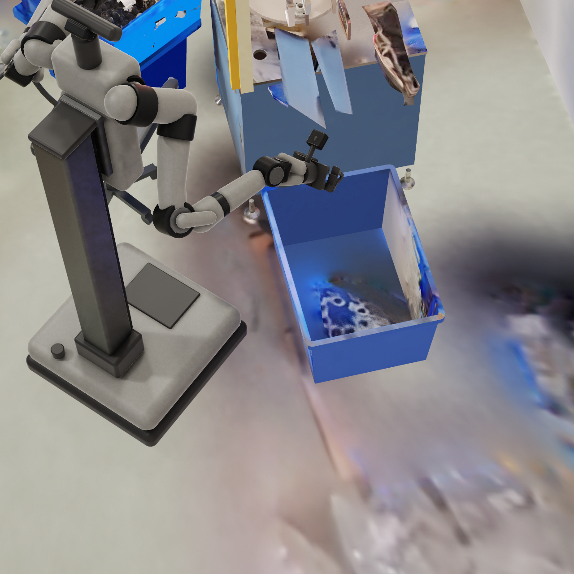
Distance from the yellow safety light curtain seen at [241, 65] to the spot at [373, 14]?
A. 1.3 feet
B. 2.9 feet
A. 1.3 feet
Work out how much farther the yellow safety light curtain seen at [241, 65] lies from the camera than the spot at [71, 161] does.
A. 5.0 feet
B. 2.3 feet
B. 2.3 feet
the depth at the spot at [313, 8]?
A. 13.6 feet
B. 27.4 feet
A. 13.6 feet
How far away does the spot at [80, 225] sit from the point where this was shot?
A. 11.5 feet
B. 8.1 feet
A. 11.5 feet
How far apart are the spot at [343, 360] and the spot at [380, 323] in real space, point to point?
A. 0.4 feet
B. 0.7 feet
B. 0.7 feet
